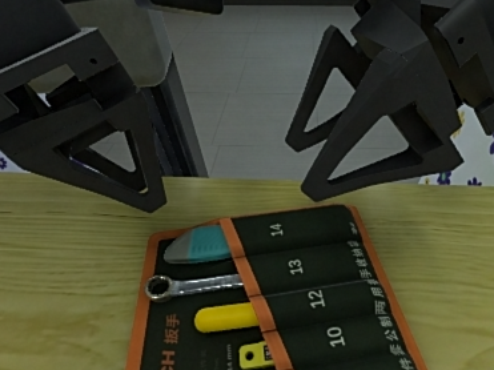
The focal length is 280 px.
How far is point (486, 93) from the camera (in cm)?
12.8
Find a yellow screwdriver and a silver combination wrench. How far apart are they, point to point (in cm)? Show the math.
Yellow screwdriver: pixel (208, 316), depth ~ 20.4 cm
Silver combination wrench: pixel (200, 286), depth ~ 23.3 cm
Difference in the image plane ~ 2.0 cm
Depth difference = 23.3 - 20.4 = 2.9 cm
Straight-line distance = sqrt(difference in the image plane**2 + depth difference**2) = sqrt(2.0**2 + 2.9**2) = 3.5 cm
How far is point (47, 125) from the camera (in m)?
0.131
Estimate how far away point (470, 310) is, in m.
0.226
